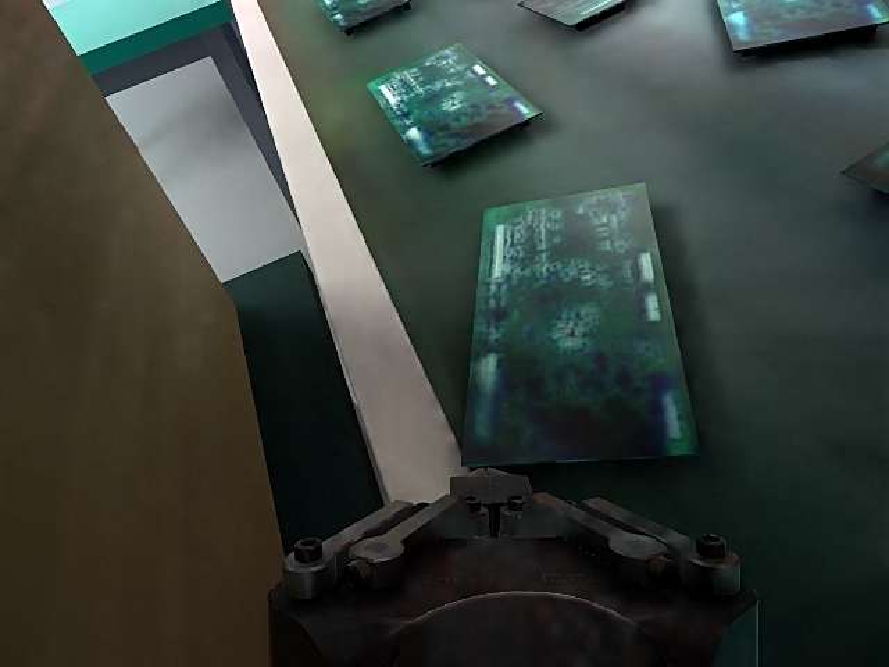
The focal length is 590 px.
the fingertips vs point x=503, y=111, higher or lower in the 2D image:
lower
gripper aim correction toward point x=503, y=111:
right 1 inch; up 8 inches
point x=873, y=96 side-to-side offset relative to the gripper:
right 10 inches
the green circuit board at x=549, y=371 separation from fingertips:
3 inches
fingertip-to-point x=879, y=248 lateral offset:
right 8 inches
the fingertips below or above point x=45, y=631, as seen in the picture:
above
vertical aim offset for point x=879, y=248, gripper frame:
up 4 inches
